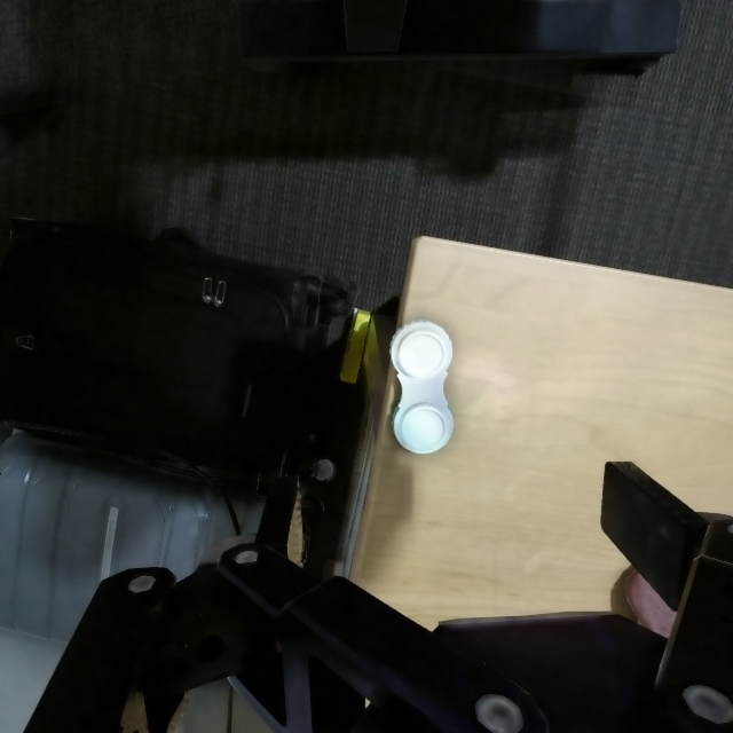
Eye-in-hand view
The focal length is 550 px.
Q: Quick one: depth of the yellow rectangular strip @ column 356, row 355 in cm?
A: I'd say 102 centimeters.
Q: Pixel column 215, row 362 is how far from the camera in cm?
A: Depth: 81 centimeters.
Q: Which is nearer to the camera, would you say: pixel column 519, row 21 or pixel column 172, row 584?
A: pixel column 172, row 584
